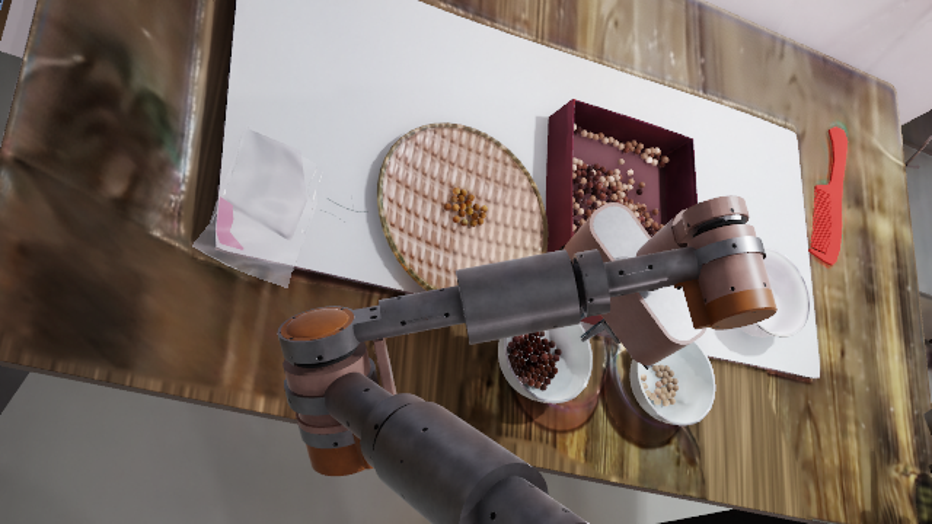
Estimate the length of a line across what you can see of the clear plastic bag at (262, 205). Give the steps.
Physical span: about 9.5 cm
Endpoints: (221, 187), (310, 226)
Apparent span = sqrt((310 - 221)^2 + (226 - 187)^2) = 97 px
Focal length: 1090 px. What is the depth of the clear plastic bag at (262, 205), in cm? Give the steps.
Distance from the camera = focal length * physical span / apparent span = 1090 * 9.5 / 97 = 106.8 cm
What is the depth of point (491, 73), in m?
1.295
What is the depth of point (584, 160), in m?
1.323
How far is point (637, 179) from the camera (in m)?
1.355
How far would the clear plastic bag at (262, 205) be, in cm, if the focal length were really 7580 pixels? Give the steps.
Distance from the camera = focal length * physical span / apparent span = 7580 * 9.5 / 97 = 742.4 cm
